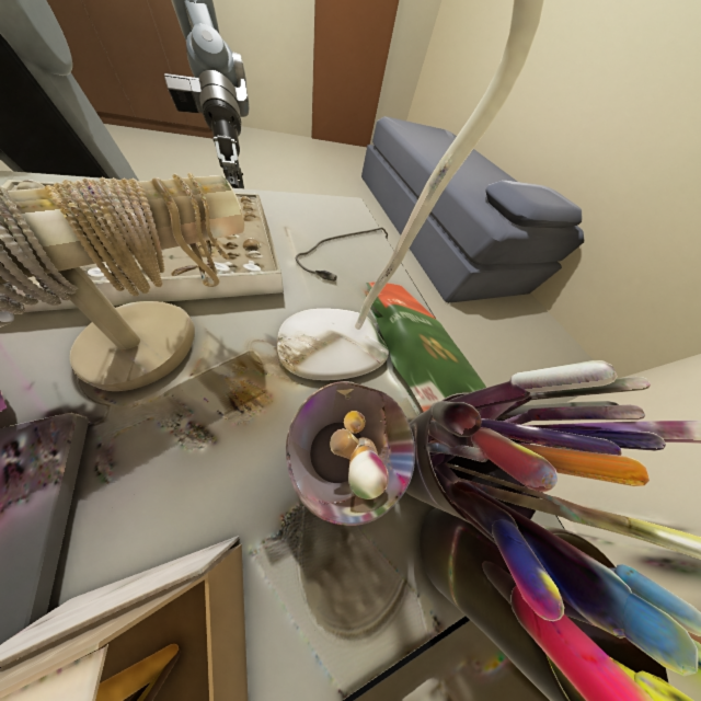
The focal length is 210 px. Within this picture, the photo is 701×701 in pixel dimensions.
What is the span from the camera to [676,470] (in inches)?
10.81

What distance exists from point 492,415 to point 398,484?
7.1cm

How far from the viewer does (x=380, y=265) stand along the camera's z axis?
1.155ft

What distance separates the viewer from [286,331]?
0.233 meters

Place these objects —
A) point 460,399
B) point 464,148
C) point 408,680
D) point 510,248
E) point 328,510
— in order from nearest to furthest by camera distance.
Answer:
1. point 464,148
2. point 328,510
3. point 460,399
4. point 408,680
5. point 510,248

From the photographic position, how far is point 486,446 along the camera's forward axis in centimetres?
8.5

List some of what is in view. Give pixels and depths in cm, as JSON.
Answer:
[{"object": "purple pen", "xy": [518, 433], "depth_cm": 10.0}, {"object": "black pen cup", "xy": [510, 469], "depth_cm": 7.3}, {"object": "white desk lamp", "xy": [314, 333], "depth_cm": 23.7}]

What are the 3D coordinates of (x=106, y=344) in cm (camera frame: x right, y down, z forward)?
(-22.1, -0.5, 18.7)

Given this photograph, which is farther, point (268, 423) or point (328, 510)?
point (268, 423)

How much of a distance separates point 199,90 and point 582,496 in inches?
38.88

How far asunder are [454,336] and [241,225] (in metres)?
1.401

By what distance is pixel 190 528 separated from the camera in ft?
0.488

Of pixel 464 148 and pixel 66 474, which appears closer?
pixel 464 148

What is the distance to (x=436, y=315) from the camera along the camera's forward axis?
1.411 m

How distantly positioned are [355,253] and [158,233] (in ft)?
0.892

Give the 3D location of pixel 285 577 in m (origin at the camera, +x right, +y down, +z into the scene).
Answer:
(-0.046, 0.161, 0.146)

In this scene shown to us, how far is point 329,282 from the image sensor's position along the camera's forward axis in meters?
0.307

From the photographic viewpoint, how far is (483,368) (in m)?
1.254
